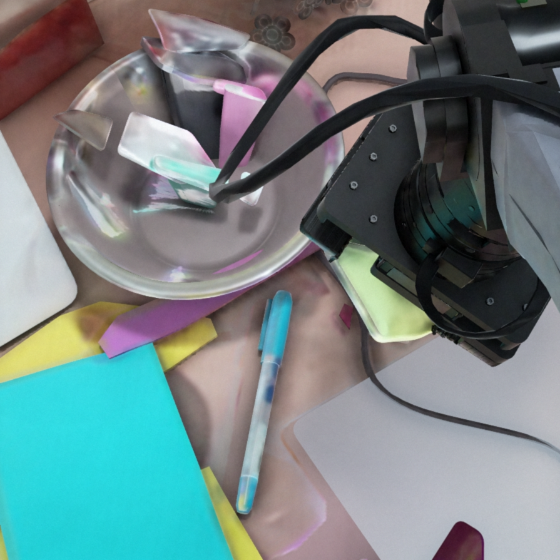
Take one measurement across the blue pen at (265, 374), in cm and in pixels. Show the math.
Real size ≈ 12.8 cm
Endpoints: (239, 513), (282, 290)
Size in the image = sqrt((282 - 239)^2 + (513 - 290)^2) = 227 px
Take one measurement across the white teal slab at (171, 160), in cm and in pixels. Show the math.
Real size ≈ 3.0 cm
Endpoints: (161, 175), (191, 133)
Size in the image = sqrt((191 - 161)^2 + (175 - 133)^2) = 52 px
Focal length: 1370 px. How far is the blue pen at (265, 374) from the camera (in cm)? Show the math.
Distance = focal length * real size / size in the image = 1370 * 12.8 / 227 = 77.3 cm
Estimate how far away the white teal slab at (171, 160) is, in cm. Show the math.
Distance = focal length * real size / size in the image = 1370 * 3.0 / 52 = 79.0 cm
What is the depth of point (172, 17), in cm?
78.5
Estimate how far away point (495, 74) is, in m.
0.382
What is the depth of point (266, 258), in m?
0.761
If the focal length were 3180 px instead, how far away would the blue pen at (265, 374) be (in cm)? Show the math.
Distance = focal length * real size / size in the image = 3180 * 12.8 / 227 = 179.3 cm
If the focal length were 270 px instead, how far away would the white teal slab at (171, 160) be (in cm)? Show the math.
Distance = focal length * real size / size in the image = 270 * 3.0 / 52 = 15.6 cm
